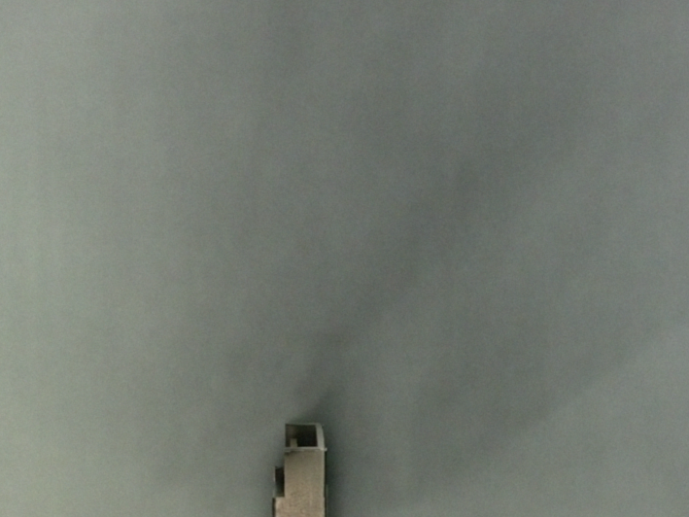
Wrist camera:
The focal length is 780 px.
From the viewpoint of this photo, point (300, 498) is 11.7 cm away.
The image puts point (325, 508) at a depth of 11.7 cm.
The scene depth at point (326, 493) is 11.7 cm.
Point (320, 458) appears at a camera distance of 11.7 cm.
The image puts point (308, 449) at a depth of 11.7 cm.
From the lens, point (317, 502) is about 11.7 cm away.
Point (309, 474) has a depth from the camera of 11.7 cm.
